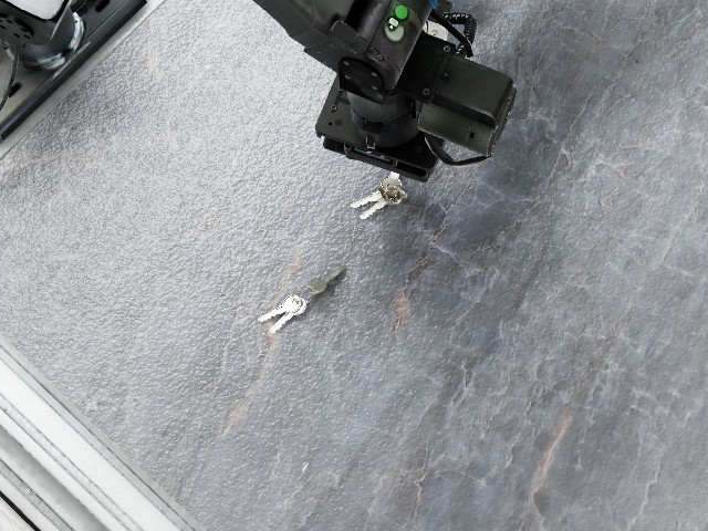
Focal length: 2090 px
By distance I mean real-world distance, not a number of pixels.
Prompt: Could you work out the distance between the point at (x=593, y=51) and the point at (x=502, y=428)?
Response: roughly 1.1 ft

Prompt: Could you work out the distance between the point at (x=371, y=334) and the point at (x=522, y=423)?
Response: roughly 0.5 ft

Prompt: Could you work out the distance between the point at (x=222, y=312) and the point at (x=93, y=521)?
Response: roughly 0.7 ft

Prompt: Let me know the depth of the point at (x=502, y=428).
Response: Somewhere near 5.7 ft.

